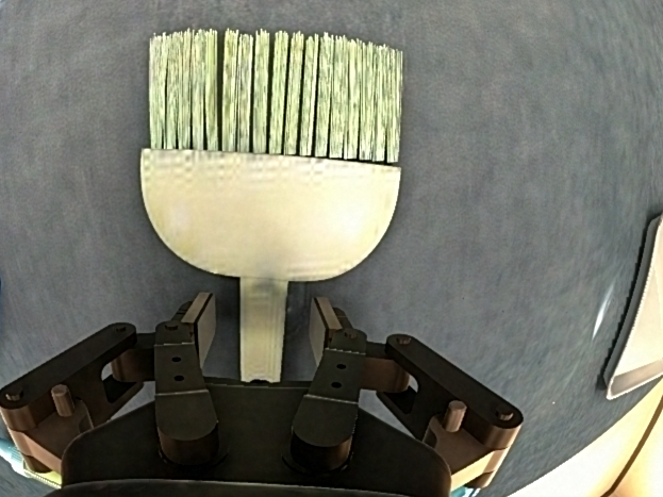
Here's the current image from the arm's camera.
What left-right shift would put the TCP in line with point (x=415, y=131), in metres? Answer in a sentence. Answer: Seen from the wrist camera, point (x=415, y=131) is offset from the fingertips by 0.077 m to the right.
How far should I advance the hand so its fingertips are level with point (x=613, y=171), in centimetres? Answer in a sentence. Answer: Moving straight along its axis, the tool tip reaches the level of point (x=613, y=171) after 1.0 cm.
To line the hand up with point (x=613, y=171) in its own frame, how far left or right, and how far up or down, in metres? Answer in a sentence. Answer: In the gripper's frame, pointing the fingers straight at point (x=613, y=171) calls for a shift of 0.268 m to the right and 0.084 m up.
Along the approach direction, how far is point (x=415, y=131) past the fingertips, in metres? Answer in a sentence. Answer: Measured along the approach axis, the fingertips are short of point (x=415, y=131) by 0.010 m.
